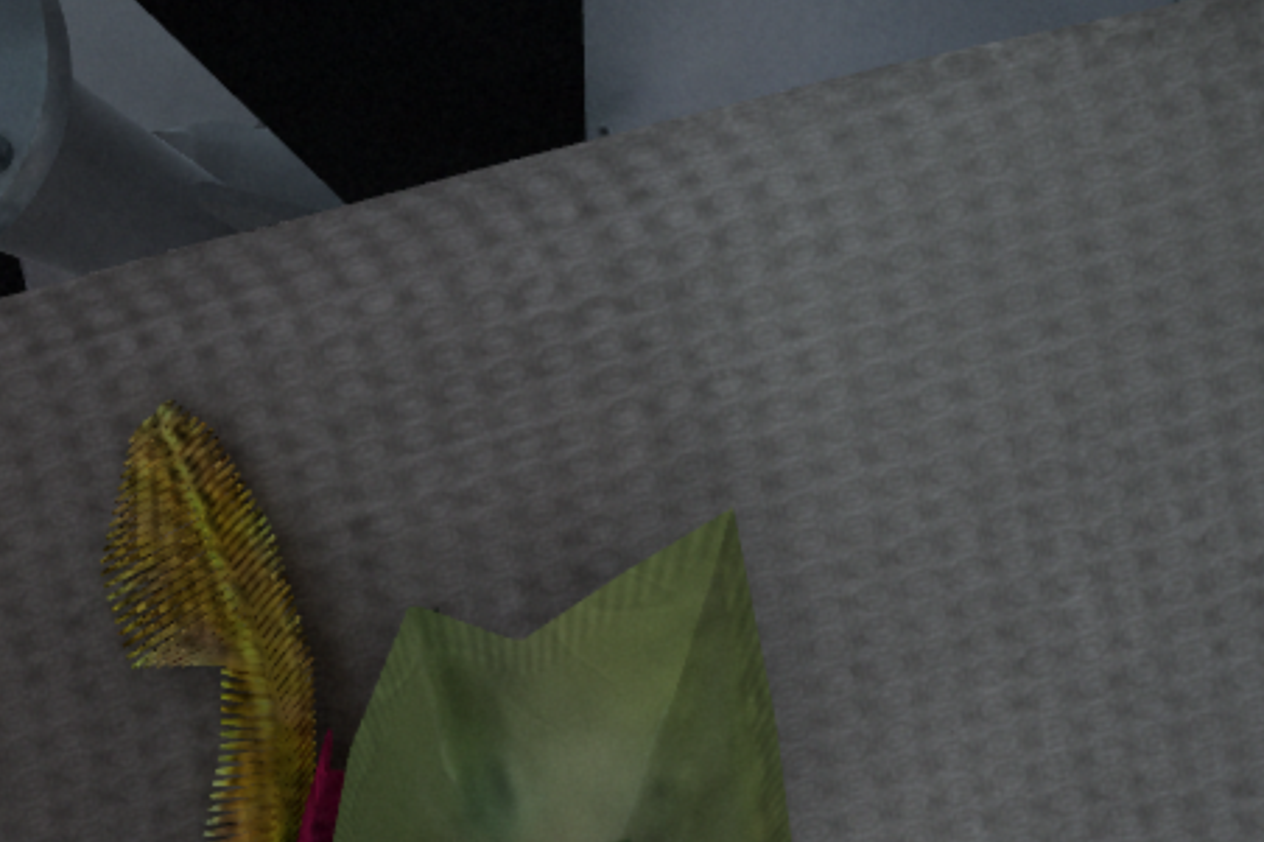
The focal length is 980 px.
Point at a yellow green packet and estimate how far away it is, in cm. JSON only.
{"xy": [535, 835], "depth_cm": 12.9}
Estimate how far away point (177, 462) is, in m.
0.220
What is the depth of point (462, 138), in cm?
48.6
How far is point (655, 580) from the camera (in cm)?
14.2
